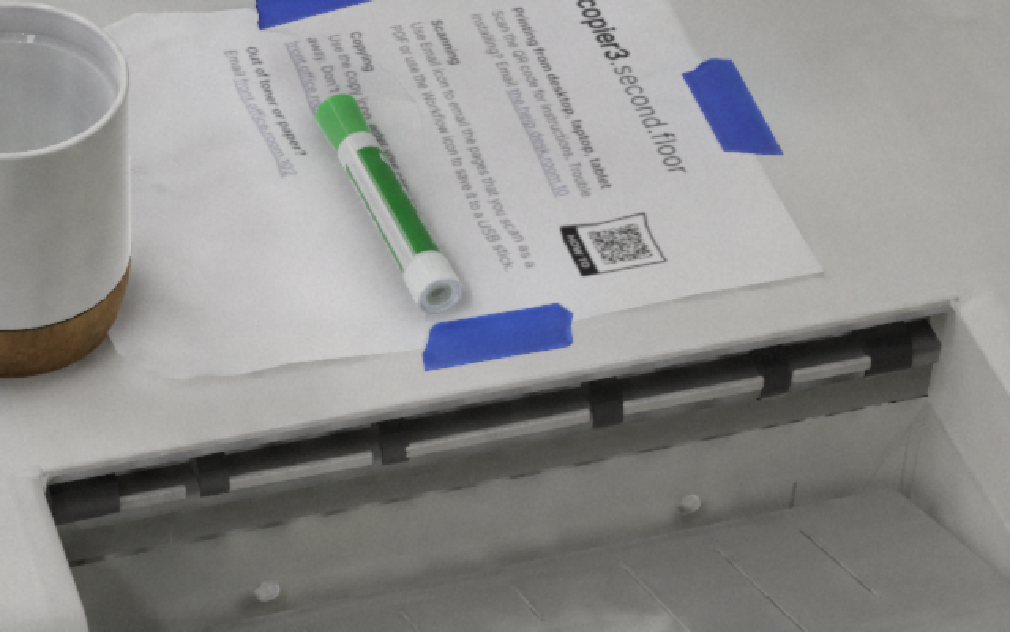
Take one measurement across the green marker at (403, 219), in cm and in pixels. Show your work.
Physical span ≈ 1.7 cm
Edges: (379, 233), (418, 211)
Span in the image = √((418 − 379)² + (233 − 211)²) = 45 px
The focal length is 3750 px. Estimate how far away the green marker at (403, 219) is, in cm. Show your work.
Depth = focal length × physical span / span in the image = 3750 × 1.7 / 45 = 141.7 cm
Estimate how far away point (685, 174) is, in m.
1.497
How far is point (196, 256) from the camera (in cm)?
144.1
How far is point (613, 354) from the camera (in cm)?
141.6
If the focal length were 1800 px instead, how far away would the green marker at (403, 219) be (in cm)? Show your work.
Depth = focal length × physical span / span in the image = 1800 × 1.7 / 45 = 68.0 cm
